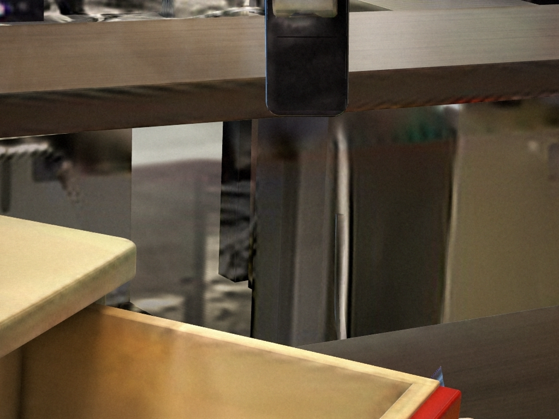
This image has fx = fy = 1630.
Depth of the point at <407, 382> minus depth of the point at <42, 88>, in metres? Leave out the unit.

-0.15

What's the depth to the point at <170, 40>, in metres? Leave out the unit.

0.67

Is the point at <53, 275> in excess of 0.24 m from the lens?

yes

